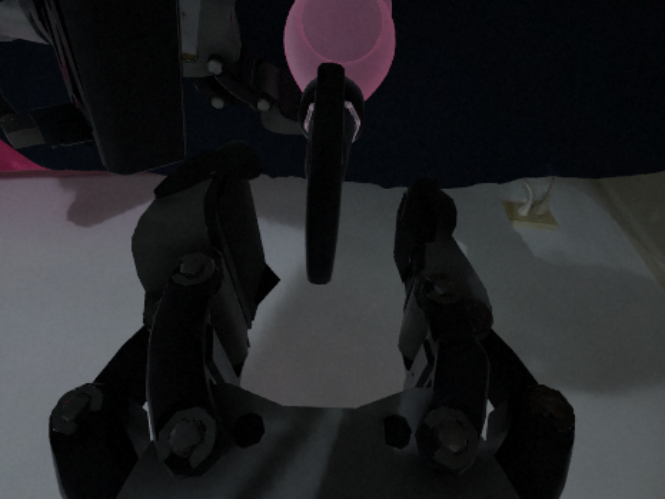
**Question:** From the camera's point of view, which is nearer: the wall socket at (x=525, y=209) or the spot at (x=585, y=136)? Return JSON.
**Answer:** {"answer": "spot at (x=585, y=136)"}

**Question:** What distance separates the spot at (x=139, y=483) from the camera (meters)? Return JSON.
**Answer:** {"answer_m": 0.060}

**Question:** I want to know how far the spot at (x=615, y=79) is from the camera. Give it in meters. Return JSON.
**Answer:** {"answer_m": 0.283}

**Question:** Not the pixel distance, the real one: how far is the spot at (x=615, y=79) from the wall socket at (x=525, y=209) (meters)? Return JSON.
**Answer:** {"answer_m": 0.465}

